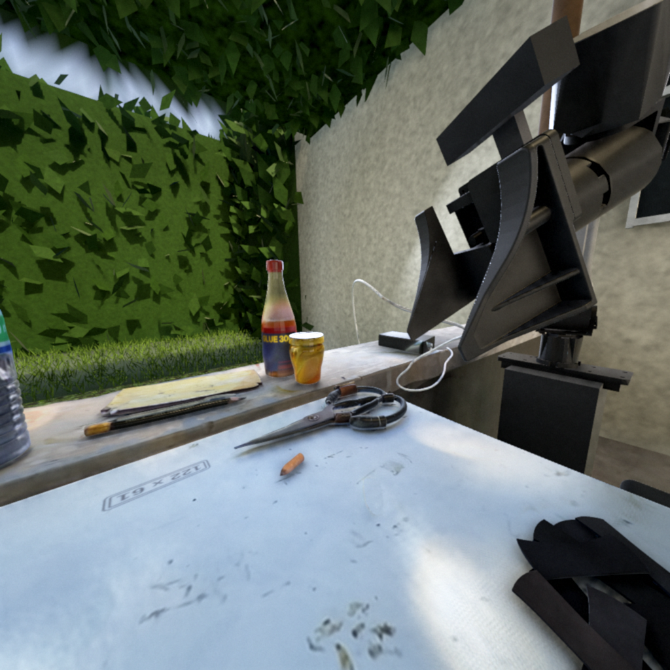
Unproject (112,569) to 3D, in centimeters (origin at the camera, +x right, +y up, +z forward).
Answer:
(-13.7, -14.5, 15.2)

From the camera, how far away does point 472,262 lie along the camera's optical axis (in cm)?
22.4

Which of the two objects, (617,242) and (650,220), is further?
(617,242)

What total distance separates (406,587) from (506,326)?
168 millimetres

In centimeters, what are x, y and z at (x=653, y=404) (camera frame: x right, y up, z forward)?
(148.9, -32.6, 115.2)

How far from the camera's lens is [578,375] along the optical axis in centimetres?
46.2

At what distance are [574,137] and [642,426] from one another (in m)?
1.748

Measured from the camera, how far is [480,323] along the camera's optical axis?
0.159m

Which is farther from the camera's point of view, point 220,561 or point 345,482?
point 345,482

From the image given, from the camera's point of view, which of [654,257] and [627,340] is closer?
[654,257]

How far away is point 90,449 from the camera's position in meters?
0.249

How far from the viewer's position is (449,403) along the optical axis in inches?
30.46

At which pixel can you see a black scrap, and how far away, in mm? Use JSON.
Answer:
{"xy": [632, 629], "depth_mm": 117}

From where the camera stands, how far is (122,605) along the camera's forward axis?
0.442 feet

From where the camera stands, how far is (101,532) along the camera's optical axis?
0.175 meters

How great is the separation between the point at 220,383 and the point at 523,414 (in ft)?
1.942

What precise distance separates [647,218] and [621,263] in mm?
193

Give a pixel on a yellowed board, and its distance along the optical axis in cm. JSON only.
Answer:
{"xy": [165, 392], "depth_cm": 37.6}

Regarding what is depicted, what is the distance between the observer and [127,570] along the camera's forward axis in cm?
15.1
